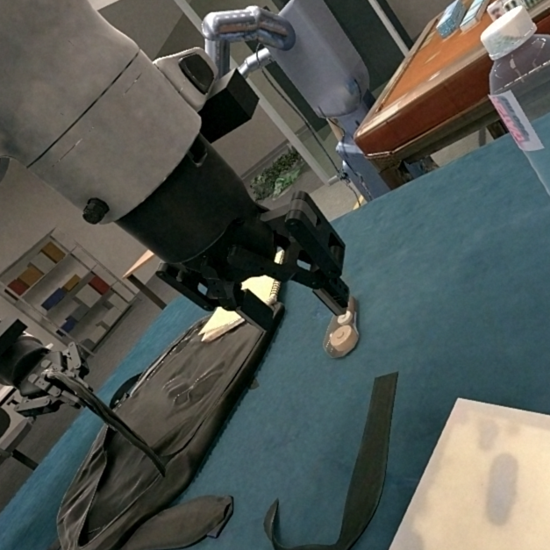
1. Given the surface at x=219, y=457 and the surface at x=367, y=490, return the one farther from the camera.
the surface at x=219, y=457
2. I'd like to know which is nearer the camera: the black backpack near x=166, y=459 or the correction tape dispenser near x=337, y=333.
the correction tape dispenser
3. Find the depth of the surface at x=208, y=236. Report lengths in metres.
0.240 meters
